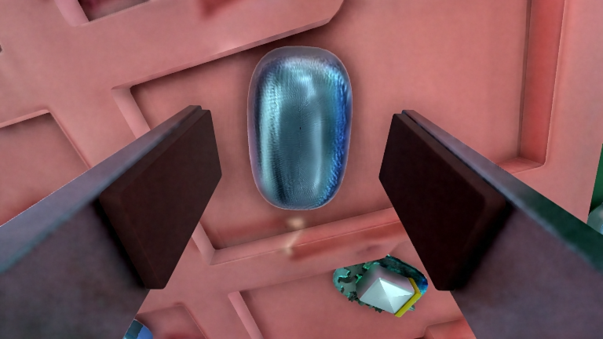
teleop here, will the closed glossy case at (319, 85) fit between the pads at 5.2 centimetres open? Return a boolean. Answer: True
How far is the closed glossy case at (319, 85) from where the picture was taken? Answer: 7.4 centimetres
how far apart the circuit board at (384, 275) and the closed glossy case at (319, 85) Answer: 9.7 centimetres
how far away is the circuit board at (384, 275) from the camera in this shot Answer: 11.8 centimetres
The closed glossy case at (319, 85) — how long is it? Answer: 5.8 centimetres
